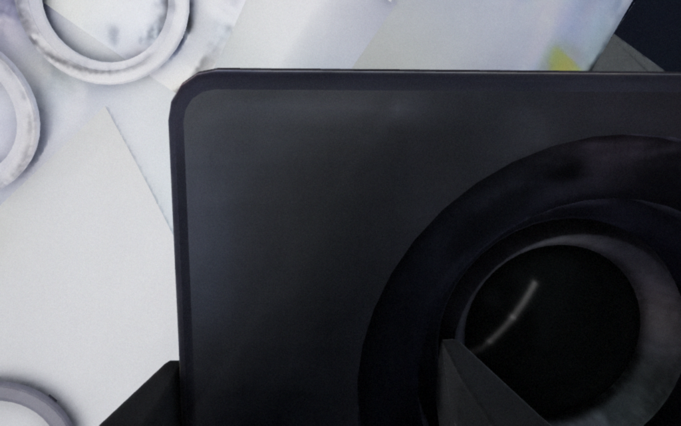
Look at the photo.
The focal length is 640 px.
From where the picture was taken, the ring at (21, 98) is about 12.7 inches away.
Aiming the tool tip at the grey ring at (38, 403) without moving forward requires 6.4 inches left and 7.6 inches down.
Compared with the jaws, the ring at (21, 98) is off to the left.
